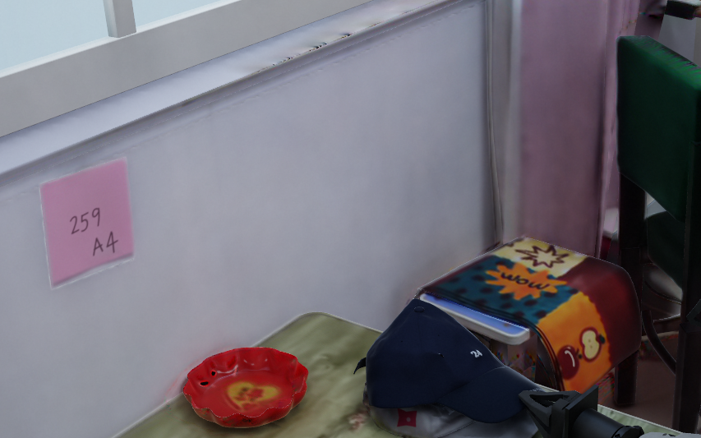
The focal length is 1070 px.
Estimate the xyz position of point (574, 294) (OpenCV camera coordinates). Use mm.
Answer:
(422, 143, 2036)

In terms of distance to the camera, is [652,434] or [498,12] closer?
[652,434]

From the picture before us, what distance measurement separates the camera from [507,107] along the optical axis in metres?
2.228

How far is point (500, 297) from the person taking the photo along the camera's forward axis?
2043mm

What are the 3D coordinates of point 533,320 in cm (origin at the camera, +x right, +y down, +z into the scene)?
(33.3, 18.4, 195.9)

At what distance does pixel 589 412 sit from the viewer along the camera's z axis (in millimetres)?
1416

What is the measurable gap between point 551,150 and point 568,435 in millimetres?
968

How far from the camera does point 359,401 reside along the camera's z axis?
1.653m

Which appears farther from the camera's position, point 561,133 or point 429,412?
point 561,133

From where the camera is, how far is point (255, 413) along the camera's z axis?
1.633 meters

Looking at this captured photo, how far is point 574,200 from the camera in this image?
7.481ft

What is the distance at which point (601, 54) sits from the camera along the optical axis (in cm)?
214.2

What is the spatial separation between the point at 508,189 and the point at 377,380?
0.854 metres

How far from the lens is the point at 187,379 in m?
1.679

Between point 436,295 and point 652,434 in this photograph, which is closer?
point 652,434

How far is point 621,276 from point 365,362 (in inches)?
26.12

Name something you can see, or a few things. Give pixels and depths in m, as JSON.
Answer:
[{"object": "colourful cloth", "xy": [591, 318], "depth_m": 2.016}, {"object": "navy blue cap", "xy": [415, 365], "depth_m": 1.541}, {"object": "pink note", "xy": [73, 241], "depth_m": 1.464}, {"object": "red fluted dish", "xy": [255, 394], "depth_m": 1.680}]

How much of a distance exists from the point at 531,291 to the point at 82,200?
3.090ft
